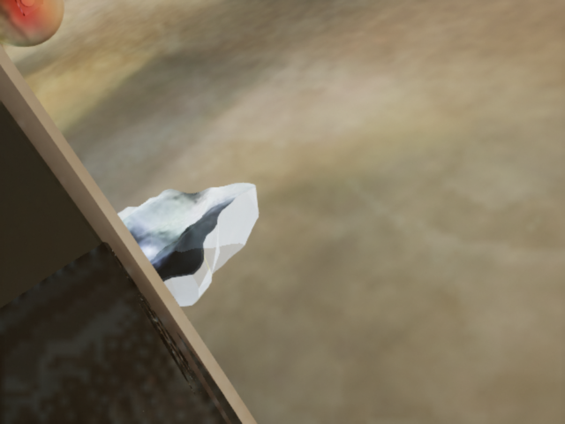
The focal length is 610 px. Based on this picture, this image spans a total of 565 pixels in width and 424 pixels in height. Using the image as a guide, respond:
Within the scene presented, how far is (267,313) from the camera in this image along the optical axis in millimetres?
197

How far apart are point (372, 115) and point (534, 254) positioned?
0.104 metres

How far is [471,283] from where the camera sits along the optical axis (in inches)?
6.88

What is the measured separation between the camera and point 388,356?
16.8 cm

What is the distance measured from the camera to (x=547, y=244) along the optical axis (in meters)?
0.175

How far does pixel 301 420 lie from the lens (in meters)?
0.163

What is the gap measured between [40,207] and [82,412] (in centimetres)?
3.6

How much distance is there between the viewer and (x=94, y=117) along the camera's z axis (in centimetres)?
36.6

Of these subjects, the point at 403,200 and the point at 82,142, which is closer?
the point at 403,200

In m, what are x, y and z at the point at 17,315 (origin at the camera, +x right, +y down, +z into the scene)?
(-0.051, 0.020, 0.117)

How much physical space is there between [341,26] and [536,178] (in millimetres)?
169

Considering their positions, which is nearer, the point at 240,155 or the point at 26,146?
the point at 26,146

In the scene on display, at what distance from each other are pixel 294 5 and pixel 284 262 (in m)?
0.219

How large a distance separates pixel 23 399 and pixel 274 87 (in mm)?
226

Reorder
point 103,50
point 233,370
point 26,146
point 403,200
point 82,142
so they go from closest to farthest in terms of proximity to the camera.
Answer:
point 26,146
point 233,370
point 403,200
point 82,142
point 103,50

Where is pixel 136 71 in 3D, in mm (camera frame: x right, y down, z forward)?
(-94, -90, 394)

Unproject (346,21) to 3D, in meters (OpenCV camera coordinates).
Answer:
(0.035, -0.103, 0.331)

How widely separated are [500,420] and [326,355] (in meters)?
0.051

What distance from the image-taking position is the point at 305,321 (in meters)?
0.188

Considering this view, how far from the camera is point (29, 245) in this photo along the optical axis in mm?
112

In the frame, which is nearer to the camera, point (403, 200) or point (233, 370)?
point (233, 370)

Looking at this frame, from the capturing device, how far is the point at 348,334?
17.8cm

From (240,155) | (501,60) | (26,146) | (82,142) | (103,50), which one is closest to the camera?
(26,146)
